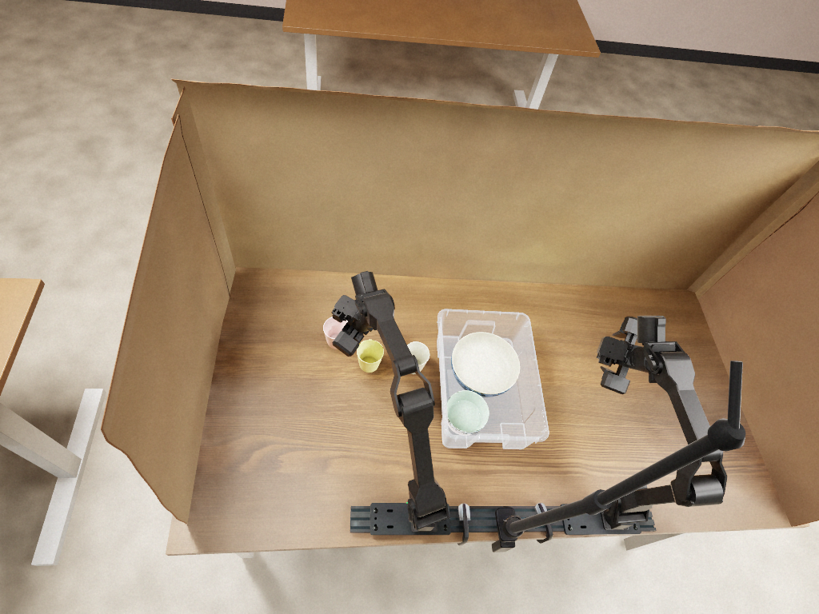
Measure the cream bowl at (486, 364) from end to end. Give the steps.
Real size ≈ 20.0 cm
Edge pixels: (461, 338), (510, 387)
Apparent size = sqrt((510 - 461)^2 + (387 - 338)^2) = 69 px
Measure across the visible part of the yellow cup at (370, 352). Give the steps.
Real size ≈ 9.5 cm
Edge pixels: (370, 339), (370, 372)
Apparent size = 372 - 339 = 33 px
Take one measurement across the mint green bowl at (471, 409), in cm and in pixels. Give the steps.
Real size ≈ 11.3 cm
Edge pixels: (467, 391), (467, 432)
Apparent size = 432 - 391 = 41 px
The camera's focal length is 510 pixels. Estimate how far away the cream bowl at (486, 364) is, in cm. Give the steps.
Distance = focal length * real size / apparent size = 510 * 20.0 / 69 = 147.8 cm
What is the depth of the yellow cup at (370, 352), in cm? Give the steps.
Distance = focal length * real size / apparent size = 510 * 9.5 / 33 = 146.8 cm
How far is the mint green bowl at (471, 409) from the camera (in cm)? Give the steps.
Distance = focal length * real size / apparent size = 510 * 11.3 / 41 = 140.6 cm
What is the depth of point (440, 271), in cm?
169.4
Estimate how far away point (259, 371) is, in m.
1.47
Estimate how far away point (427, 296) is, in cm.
168.1
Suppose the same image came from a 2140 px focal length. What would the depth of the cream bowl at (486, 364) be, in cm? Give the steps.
Distance = focal length * real size / apparent size = 2140 * 20.0 / 69 = 620.3 cm
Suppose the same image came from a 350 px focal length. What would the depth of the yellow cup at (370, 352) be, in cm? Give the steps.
Distance = focal length * real size / apparent size = 350 * 9.5 / 33 = 100.8 cm
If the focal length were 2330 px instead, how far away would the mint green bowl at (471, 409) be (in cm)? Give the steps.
Distance = focal length * real size / apparent size = 2330 * 11.3 / 41 = 642.2 cm
